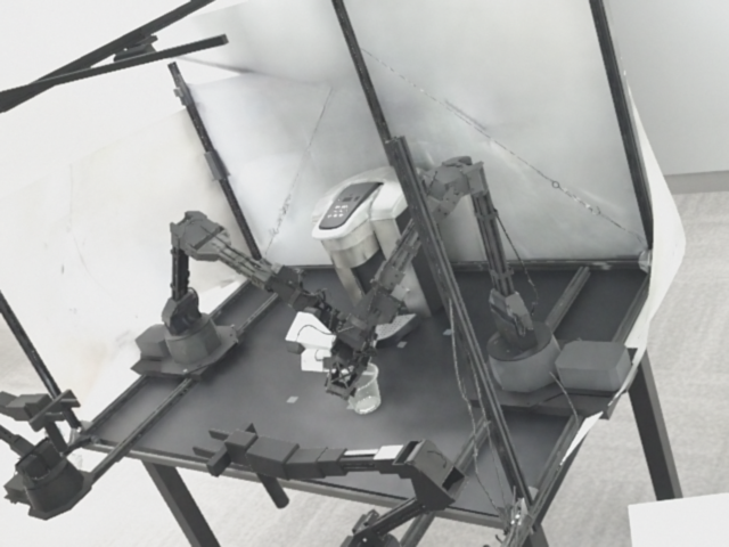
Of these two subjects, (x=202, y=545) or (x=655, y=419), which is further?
(x=202, y=545)

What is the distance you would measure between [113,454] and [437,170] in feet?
3.33

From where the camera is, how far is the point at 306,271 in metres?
2.48

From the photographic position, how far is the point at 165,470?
2157 millimetres

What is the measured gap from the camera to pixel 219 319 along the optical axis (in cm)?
242.3

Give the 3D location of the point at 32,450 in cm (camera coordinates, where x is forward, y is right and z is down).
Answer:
(181.9, -69.3, 37.0)

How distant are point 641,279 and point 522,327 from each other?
0.46m

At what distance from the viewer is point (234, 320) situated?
2.38 meters

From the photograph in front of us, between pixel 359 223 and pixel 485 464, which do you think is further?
pixel 359 223

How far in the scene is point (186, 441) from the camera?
193.1cm

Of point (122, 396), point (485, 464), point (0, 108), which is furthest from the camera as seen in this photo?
point (122, 396)

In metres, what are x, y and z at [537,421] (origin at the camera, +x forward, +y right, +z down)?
(1.579, 0.313, 0.267)

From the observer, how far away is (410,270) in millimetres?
1970

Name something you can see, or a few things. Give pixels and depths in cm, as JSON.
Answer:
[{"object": "perforated drip tray", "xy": [395, 337], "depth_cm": 197.0}]

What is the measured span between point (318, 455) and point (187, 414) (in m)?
0.89

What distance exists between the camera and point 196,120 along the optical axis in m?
2.37

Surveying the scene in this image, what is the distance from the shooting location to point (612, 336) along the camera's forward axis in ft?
5.65

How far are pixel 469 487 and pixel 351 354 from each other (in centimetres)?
30.3
